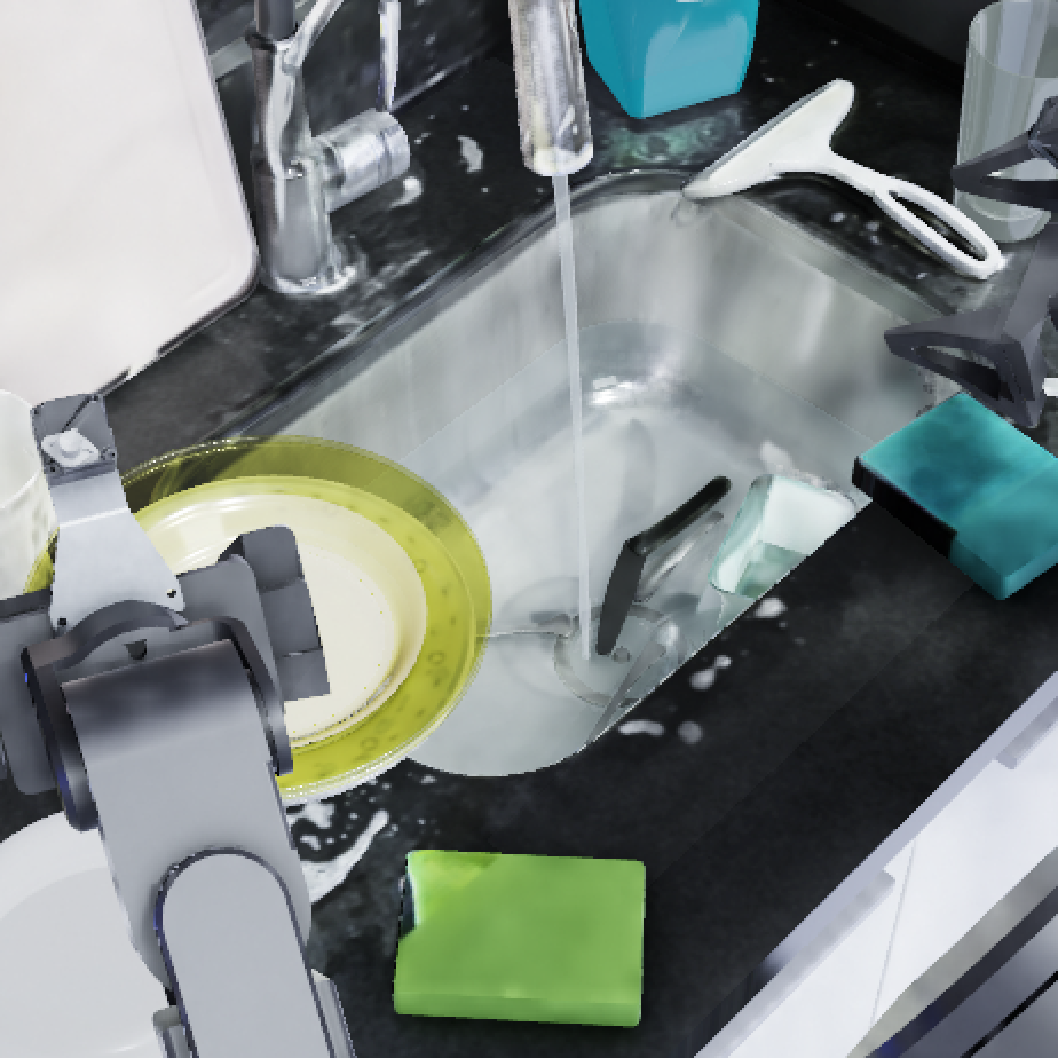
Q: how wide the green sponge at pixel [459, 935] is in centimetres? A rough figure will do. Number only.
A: 11
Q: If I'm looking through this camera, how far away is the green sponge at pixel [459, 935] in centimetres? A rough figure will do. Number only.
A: 101
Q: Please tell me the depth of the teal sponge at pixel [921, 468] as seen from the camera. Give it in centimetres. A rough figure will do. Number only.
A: 119
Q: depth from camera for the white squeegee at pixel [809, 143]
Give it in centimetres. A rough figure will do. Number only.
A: 137
